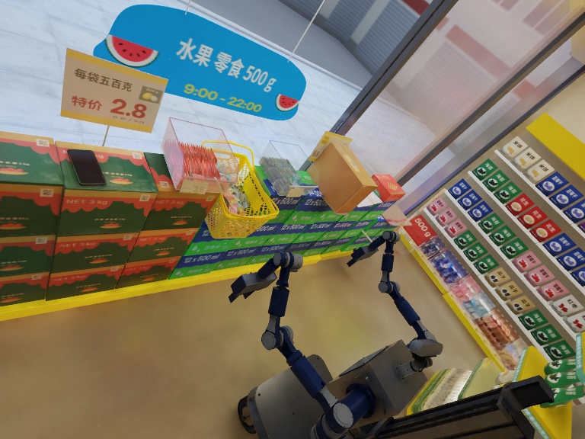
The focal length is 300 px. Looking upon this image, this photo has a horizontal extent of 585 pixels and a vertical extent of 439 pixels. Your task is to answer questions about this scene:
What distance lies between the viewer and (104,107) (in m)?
1.019

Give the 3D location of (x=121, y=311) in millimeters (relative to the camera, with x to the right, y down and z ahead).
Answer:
(-950, 510, 1653)

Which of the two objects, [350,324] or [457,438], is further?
[350,324]

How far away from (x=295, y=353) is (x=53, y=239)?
3.263 ft

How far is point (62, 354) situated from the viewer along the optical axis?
1397 millimetres

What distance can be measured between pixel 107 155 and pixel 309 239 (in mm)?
1579

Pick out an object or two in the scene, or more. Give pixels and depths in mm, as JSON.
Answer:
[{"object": "yellow plastic basket", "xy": [249, 190], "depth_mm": 1667}, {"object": "clear plastic bin", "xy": [273, 153], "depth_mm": 1580}, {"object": "brown cardboard box", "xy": [349, 183], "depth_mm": 1740}, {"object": "sign", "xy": [132, 91], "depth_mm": 1017}, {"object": "black phone", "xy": [92, 174], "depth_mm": 1008}]

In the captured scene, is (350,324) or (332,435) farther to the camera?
(350,324)

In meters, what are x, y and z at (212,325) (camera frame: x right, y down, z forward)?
(-0.513, 0.674, 1.901)

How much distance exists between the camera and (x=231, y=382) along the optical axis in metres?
1.751

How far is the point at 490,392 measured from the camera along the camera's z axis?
3.294 ft

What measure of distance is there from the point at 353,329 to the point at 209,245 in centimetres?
158.0

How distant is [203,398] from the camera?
1616 millimetres

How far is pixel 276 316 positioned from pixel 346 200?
0.942 metres

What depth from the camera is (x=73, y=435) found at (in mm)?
1254

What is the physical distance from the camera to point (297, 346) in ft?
7.108

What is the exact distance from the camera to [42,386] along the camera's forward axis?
129.3 centimetres

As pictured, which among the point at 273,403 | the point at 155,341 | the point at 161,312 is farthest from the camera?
the point at 161,312
